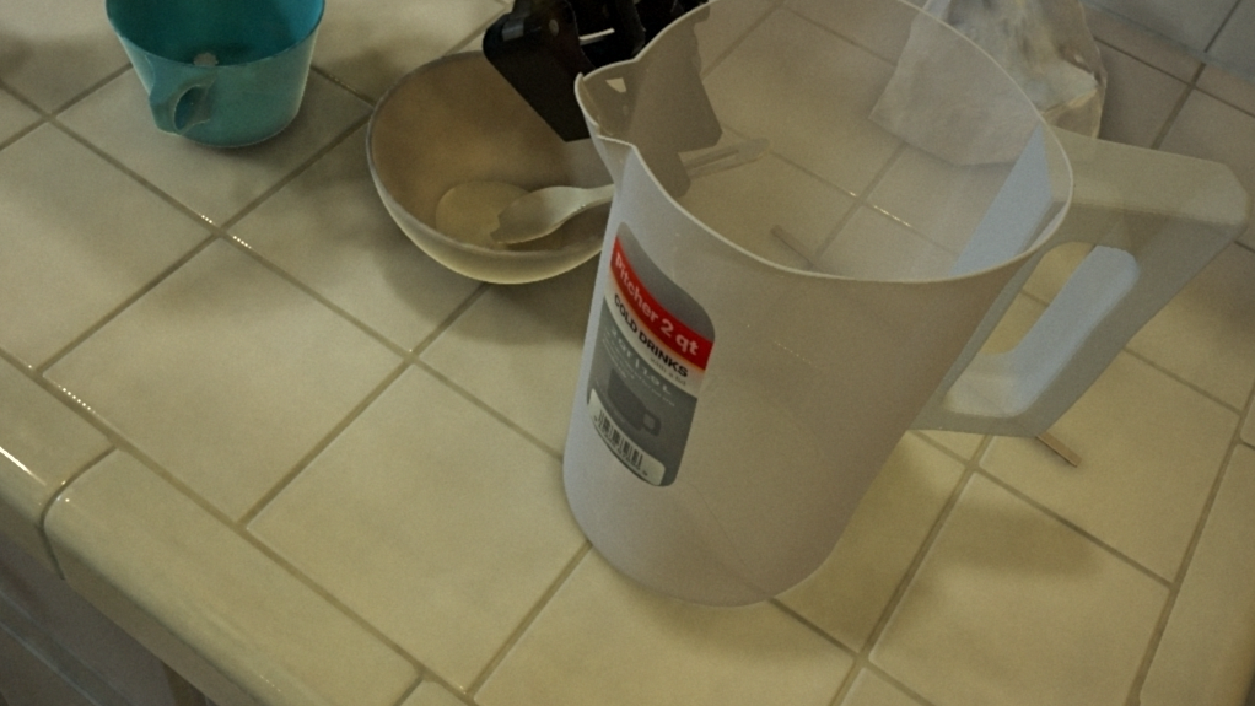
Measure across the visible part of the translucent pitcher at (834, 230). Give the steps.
Real size ≈ 17.7 cm
Endpoints: (698, 7), (958, 432)
Apparent size = sqrt((958 - 698)^2 + (432 - 7)^2) = 498 px
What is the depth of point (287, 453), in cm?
50.4
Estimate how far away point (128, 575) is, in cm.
46.7
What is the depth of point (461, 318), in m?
0.558
